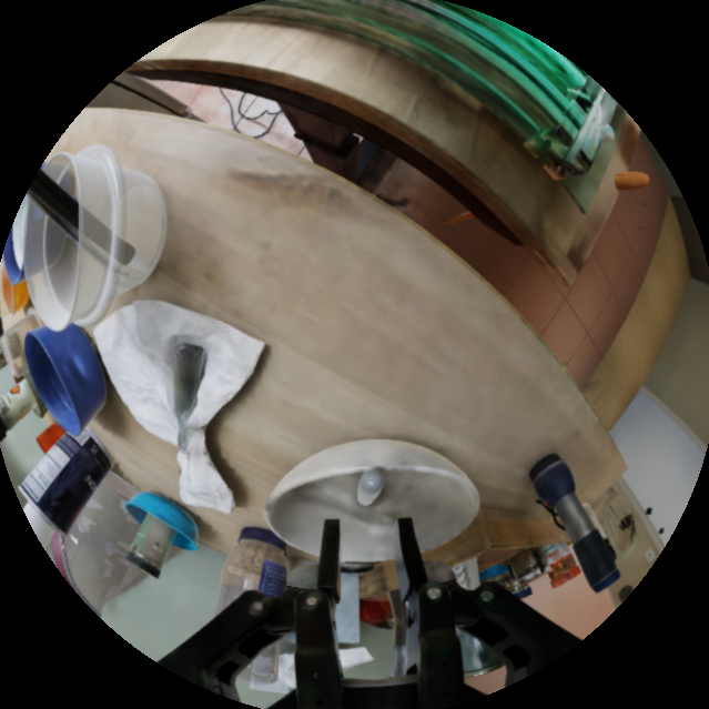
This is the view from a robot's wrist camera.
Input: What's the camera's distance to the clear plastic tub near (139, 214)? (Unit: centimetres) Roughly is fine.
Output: About 7 centimetres.
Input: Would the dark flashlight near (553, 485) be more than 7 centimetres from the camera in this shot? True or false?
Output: True.
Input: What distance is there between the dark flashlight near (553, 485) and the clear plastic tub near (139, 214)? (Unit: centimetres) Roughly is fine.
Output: About 35 centimetres.
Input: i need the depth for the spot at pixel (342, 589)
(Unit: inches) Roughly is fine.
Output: About 10 inches.
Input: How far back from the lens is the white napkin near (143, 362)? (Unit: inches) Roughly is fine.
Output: About 6 inches.
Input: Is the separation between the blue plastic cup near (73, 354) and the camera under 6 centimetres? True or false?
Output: False.
